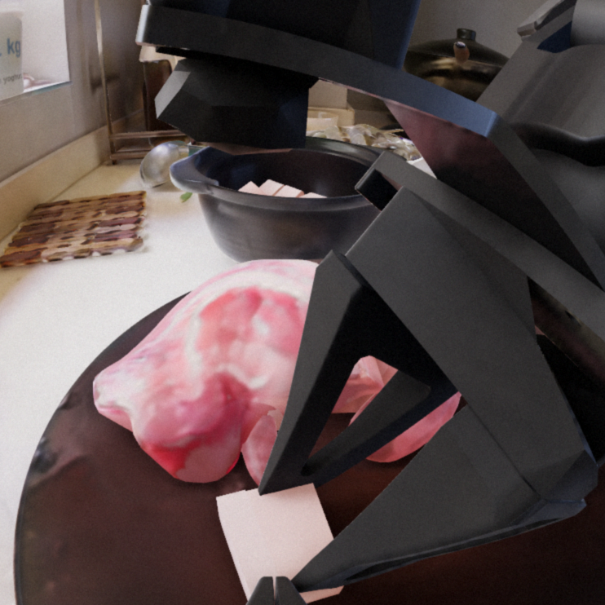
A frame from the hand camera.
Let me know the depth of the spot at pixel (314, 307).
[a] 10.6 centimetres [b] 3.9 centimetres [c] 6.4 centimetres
[a]
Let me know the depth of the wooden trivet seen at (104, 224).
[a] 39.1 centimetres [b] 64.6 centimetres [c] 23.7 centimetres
[a]
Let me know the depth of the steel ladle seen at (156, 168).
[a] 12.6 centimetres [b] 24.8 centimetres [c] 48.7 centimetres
[c]
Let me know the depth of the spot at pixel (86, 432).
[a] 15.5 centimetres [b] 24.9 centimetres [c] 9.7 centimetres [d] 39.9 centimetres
[a]
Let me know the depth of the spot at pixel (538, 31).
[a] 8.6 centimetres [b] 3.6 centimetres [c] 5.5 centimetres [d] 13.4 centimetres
[a]
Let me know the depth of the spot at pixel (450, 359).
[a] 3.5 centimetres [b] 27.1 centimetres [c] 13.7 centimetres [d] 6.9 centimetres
[d]
